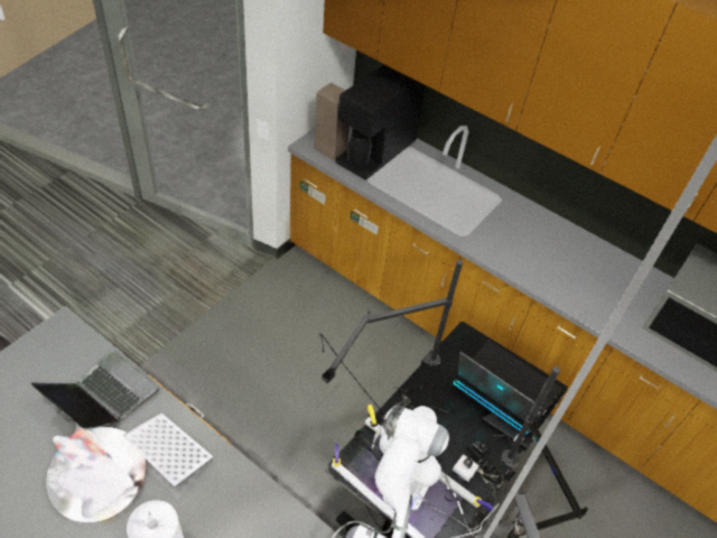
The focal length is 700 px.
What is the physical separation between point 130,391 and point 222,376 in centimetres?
117.3

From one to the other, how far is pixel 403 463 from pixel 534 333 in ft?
5.818

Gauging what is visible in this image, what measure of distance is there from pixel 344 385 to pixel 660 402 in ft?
5.633

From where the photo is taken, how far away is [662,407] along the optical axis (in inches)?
135.80

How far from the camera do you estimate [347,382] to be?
13.646 feet

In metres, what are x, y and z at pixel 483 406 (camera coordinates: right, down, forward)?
(0.564, 0.620, 3.167)

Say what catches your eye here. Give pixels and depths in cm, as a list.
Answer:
- laptop [80,402]: 284.2 cm
- plate [101,472]: 270.5 cm
- dotted white board [180,463]: 274.6 cm

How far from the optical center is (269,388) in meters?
4.091

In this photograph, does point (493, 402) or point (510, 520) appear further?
point (510, 520)

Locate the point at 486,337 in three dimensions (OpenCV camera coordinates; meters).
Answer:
(0.624, 0.335, 3.412)

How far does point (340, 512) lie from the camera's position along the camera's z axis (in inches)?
143.39

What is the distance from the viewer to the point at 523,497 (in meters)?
2.367

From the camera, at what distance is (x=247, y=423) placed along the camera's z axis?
3.934 metres

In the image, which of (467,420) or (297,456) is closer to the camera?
(467,420)

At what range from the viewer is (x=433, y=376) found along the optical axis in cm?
325.1

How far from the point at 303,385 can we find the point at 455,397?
1216mm

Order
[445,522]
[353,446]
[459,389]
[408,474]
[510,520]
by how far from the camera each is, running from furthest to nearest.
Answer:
[510,520] → [459,389] → [353,446] → [445,522] → [408,474]

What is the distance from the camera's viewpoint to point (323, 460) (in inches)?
150.63
